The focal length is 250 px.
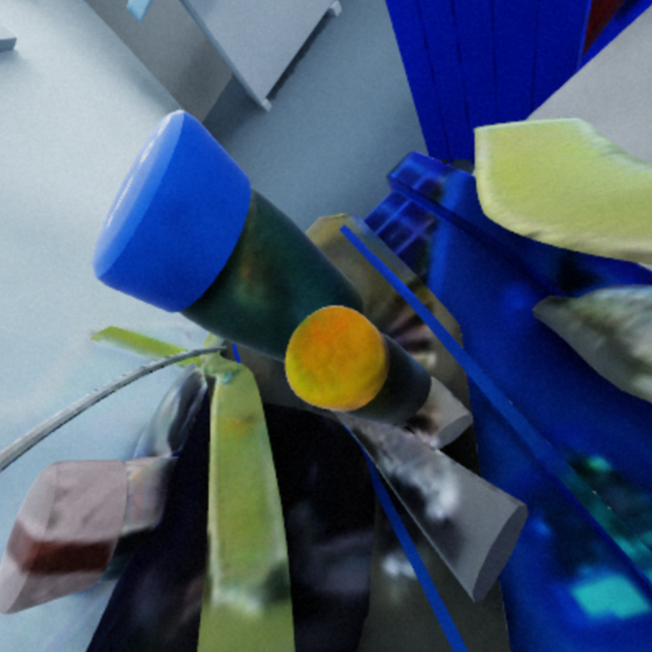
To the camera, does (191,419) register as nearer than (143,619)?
No

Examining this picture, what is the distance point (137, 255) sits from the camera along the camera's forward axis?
0.083 meters

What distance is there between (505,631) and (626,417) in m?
0.096

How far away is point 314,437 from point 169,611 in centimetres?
10.7

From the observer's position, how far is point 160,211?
3.16 inches

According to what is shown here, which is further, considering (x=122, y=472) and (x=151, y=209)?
(x=122, y=472)

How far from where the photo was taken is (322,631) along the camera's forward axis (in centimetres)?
10.4

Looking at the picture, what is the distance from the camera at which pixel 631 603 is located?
7.8 cm

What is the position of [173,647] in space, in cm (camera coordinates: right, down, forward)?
(-7.0, 14.8, 9.7)

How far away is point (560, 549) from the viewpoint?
9.2cm

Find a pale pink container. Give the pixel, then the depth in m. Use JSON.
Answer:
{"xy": [110, 516], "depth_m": 0.152}

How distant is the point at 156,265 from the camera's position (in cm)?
8.7

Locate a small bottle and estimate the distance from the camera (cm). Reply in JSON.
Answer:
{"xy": [332, 355], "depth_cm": 8.0}

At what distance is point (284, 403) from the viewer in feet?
0.619

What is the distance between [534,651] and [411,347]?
0.132 metres

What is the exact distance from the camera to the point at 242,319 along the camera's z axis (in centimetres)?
11.6

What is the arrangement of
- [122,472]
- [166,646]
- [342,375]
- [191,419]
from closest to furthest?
[342,375]
[166,646]
[122,472]
[191,419]

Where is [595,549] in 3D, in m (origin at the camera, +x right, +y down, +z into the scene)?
(0.102, 0.085, 0.087)

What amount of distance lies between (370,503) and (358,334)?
108 millimetres
